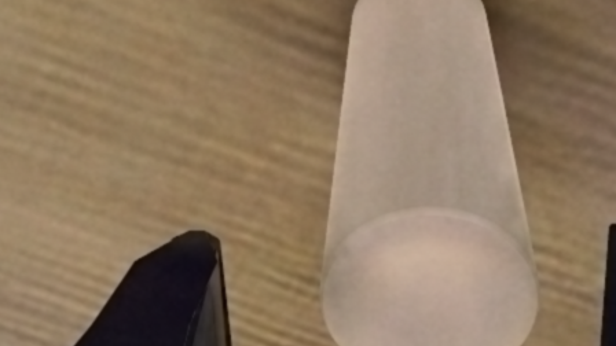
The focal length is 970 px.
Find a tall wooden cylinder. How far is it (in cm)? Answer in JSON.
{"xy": [453, 192], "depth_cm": 12.5}
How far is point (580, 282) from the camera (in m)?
0.24
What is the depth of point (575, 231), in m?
0.23
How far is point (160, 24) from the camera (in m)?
0.21
